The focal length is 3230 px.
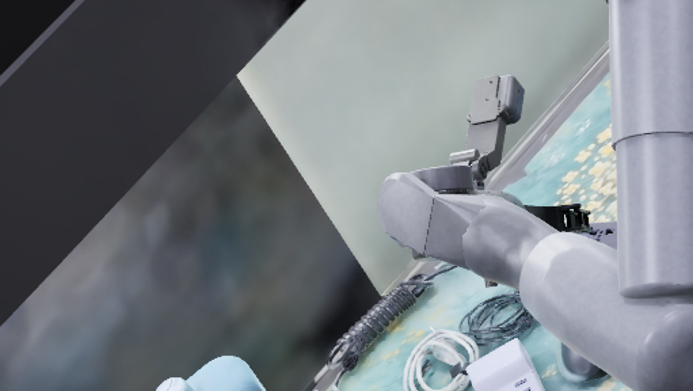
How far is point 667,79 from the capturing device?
100.93 inches

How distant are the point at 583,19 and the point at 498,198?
74.0 cm

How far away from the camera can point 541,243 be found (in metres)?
2.663

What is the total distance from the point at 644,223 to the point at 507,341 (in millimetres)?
644

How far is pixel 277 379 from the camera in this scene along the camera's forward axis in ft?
10.696

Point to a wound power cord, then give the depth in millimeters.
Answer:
(369,326), 3270 millimeters

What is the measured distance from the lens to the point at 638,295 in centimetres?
254.6

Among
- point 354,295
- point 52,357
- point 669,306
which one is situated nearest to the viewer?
point 669,306

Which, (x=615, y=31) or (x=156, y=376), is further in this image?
(x=156, y=376)

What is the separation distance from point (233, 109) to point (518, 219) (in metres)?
0.535

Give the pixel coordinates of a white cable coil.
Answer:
(446, 348)

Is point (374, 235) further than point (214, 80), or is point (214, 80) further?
point (374, 235)

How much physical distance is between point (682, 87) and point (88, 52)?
47.3 cm

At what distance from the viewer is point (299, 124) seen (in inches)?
127.47

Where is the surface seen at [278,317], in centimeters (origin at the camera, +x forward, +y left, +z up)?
(324.9, 6.8, -12.2)

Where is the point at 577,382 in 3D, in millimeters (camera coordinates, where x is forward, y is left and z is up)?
(3059, -218, -177)

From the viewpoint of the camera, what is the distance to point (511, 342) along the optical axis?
3.119m

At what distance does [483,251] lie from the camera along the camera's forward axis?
8.920 ft

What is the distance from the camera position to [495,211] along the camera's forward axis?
8.946ft

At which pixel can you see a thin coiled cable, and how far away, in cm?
(516, 293), 320.1 cm
